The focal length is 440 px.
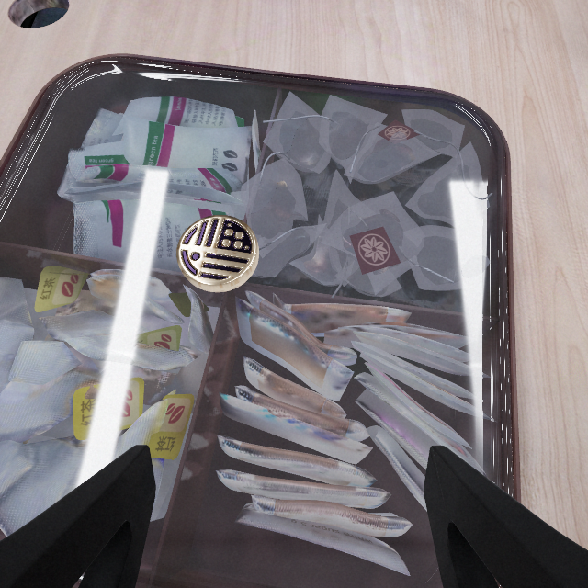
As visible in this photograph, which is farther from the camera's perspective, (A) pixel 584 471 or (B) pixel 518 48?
(B) pixel 518 48

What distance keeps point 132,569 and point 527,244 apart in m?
0.272

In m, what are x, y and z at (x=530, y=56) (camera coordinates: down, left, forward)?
(-0.185, -0.185, 0.340)

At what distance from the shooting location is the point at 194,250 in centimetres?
17.7

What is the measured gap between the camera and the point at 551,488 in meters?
0.217

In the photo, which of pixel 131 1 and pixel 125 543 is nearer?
pixel 125 543

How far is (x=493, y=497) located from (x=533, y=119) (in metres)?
0.322

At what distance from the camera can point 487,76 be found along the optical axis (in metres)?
0.331

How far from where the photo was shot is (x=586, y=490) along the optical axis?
0.217 metres

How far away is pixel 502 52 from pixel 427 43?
0.058 m

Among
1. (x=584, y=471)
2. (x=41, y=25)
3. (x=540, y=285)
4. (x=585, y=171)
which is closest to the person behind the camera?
(x=584, y=471)

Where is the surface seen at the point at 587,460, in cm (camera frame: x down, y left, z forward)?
(8.5, -15.0, 22.2)

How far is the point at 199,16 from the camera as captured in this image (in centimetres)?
36.1

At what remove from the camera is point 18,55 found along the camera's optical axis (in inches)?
13.56

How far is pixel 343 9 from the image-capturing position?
1.193ft

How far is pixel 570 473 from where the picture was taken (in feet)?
0.722

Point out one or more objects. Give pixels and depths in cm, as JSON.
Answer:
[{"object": "brown tea box", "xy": [5, 161], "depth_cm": 22.4}]

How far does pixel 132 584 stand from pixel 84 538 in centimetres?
2.7
